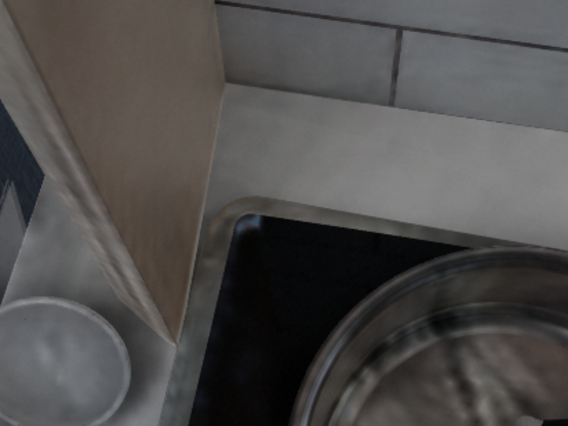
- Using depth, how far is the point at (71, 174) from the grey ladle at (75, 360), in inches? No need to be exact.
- About 3 inches.
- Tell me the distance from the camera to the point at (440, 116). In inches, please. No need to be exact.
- About 11 inches.
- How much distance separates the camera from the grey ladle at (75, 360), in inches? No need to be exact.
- About 9 inches.
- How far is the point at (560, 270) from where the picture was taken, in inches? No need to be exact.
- About 8 inches.
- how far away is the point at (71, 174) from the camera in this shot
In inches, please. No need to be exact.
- About 7 inches.
